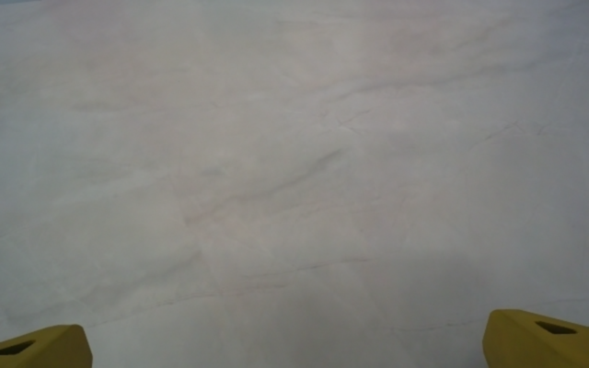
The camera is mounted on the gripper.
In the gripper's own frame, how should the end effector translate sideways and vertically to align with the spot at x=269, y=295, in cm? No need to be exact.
Left by 1 cm / down by 5 cm.

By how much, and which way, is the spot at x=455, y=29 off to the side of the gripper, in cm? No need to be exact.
Right by 13 cm.

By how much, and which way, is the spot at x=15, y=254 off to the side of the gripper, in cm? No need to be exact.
Left by 14 cm.

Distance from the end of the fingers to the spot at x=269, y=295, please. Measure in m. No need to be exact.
0.08 m.

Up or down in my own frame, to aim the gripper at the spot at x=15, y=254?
Down.

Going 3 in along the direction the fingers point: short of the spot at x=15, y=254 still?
Yes.

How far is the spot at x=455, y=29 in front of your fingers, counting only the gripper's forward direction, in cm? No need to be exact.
24 cm.

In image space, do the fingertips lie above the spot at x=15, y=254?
No.

